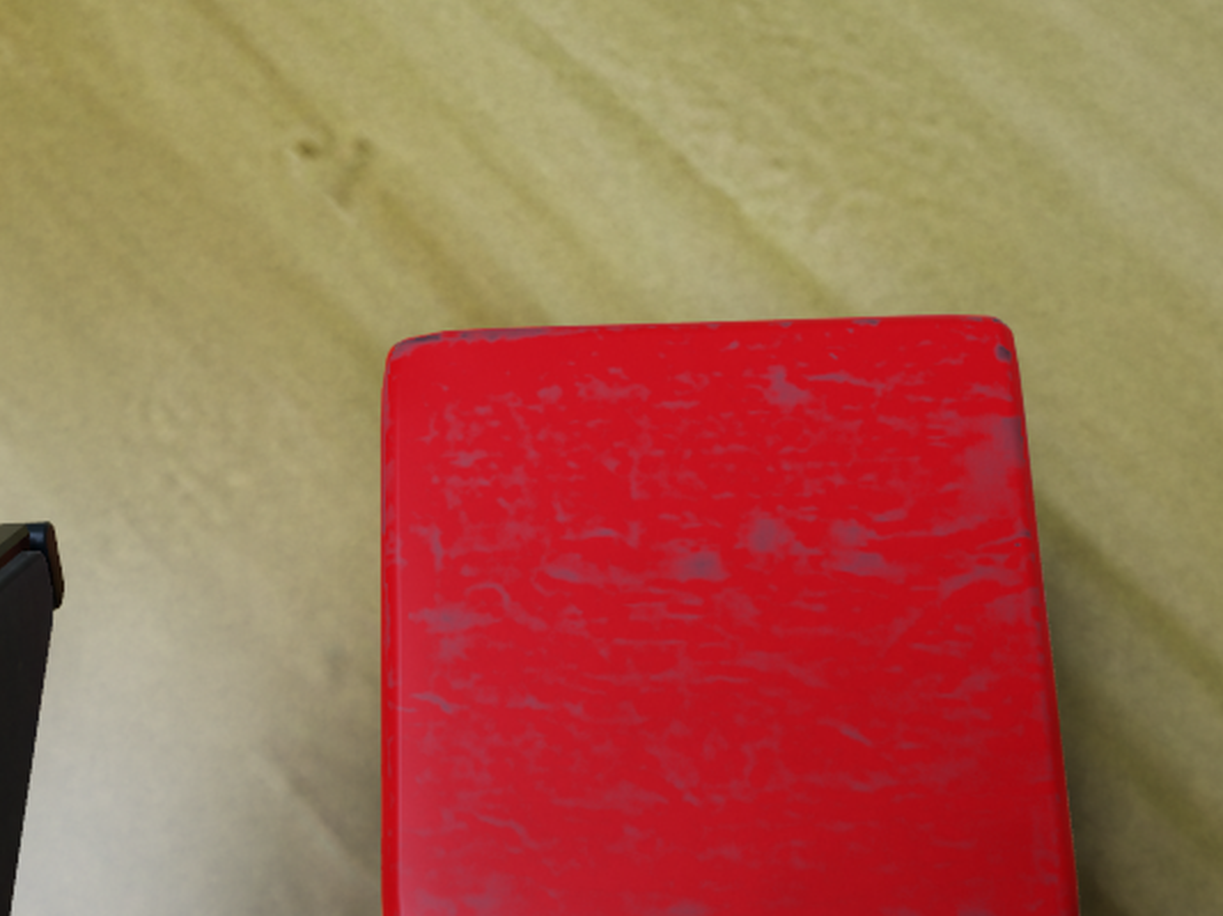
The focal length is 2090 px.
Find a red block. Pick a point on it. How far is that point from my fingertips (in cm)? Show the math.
Where the fingertips would meet: pixel (686, 541), depth ≈ 12.6 cm
Red block: pixel (609, 742), depth ≈ 12.3 cm
Ahead = object depth - fingertip depth = 12.3 - 12.6 = -0.3 cm
Right of the fingertips ≈ -0.5 cm
Down from the fingertips ≈ 1.2 cm
Total distance = sqrt(ahead^2 + right^2 + down^2) = sqrt((-0.3)^2 + (-0.5)^2 + 1.2^2) = 1.3 cm
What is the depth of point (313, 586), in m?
0.171
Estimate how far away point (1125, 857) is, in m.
0.159
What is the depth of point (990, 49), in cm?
18.3
